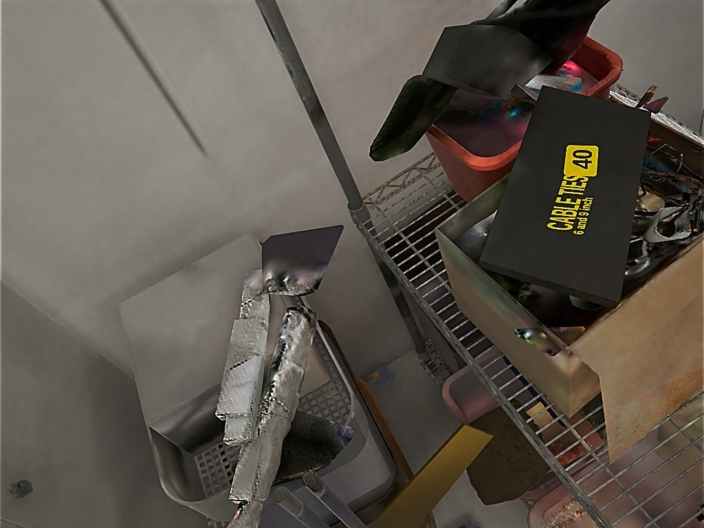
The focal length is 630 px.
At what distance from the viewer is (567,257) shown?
69.6cm

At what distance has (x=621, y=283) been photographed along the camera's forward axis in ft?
2.23

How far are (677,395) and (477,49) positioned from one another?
49.8 centimetres

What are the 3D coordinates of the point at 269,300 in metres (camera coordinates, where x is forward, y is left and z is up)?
(0.983, 0.127, -0.056)

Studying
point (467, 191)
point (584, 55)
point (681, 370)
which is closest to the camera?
point (681, 370)

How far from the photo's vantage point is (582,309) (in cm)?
74.6

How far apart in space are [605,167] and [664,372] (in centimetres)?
24.8

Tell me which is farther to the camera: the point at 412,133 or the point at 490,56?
the point at 412,133

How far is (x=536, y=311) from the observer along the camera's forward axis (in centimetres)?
76.2

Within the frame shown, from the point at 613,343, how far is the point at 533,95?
371mm

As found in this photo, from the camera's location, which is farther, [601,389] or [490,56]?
[490,56]

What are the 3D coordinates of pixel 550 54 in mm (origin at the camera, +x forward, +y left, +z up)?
(918, -287, 303)

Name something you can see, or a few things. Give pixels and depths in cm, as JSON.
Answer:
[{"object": "black box", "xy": [533, 236], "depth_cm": 70.9}]

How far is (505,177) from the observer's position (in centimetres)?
83.7

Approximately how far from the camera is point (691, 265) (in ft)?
2.29

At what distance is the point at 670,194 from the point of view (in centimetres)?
77.1

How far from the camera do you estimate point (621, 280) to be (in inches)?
26.82

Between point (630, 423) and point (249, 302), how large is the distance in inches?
21.67
